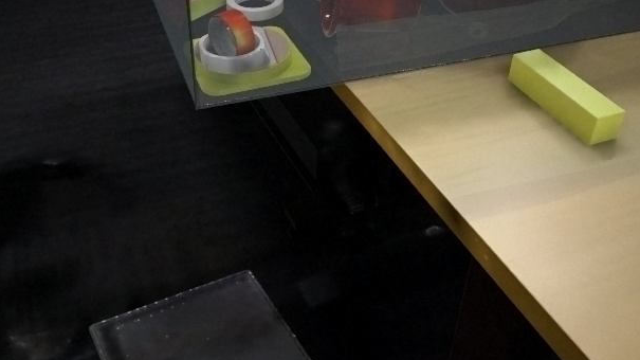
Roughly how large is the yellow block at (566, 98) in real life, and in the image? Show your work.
Physical size ≈ 10.2 cm
Opposite edges: (512, 59), (617, 135)
Size in the image = √((617 − 512)² + (135 − 59)²) = 130 px
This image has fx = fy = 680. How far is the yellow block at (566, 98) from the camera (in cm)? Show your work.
Depth = focal length × physical size ÷ size in the image = 680 × 10.2 ÷ 130 = 53.4 cm
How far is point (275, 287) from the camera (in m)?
1.512
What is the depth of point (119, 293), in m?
1.508
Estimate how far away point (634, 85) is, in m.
0.559
